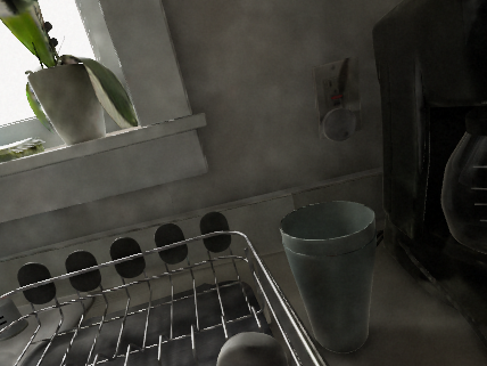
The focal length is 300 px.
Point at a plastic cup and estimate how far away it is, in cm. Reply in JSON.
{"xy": [348, 300], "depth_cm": 28.0}
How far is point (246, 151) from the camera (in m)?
0.526
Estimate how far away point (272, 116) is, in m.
0.506
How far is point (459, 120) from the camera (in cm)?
36.9
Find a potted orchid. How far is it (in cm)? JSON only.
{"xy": [59, 97], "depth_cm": 45.6}
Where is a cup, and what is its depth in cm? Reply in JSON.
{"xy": [351, 227], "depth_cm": 32.1}
